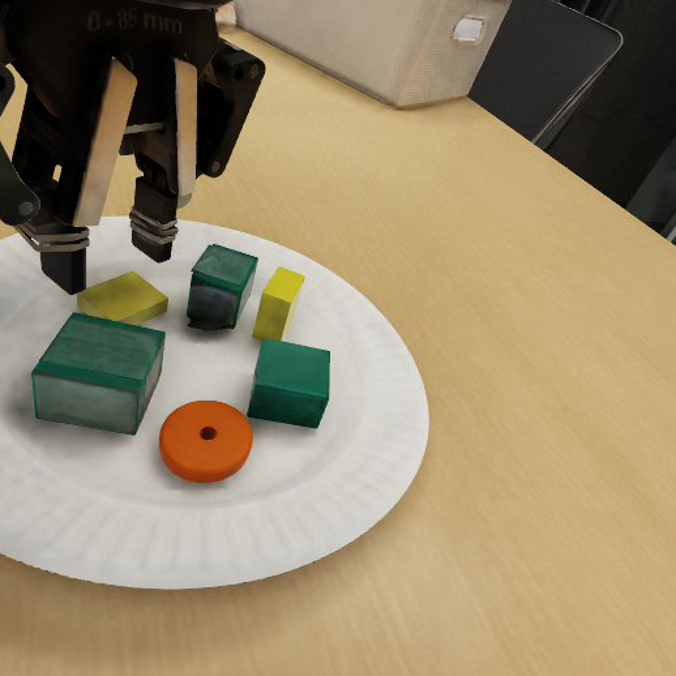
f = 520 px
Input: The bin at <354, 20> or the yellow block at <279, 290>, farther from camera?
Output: bin
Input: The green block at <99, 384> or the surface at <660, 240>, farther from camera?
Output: surface at <660, 240>
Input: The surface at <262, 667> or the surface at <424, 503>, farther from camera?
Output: surface at <424, 503>
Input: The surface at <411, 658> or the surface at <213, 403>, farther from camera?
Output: surface at <213, 403>
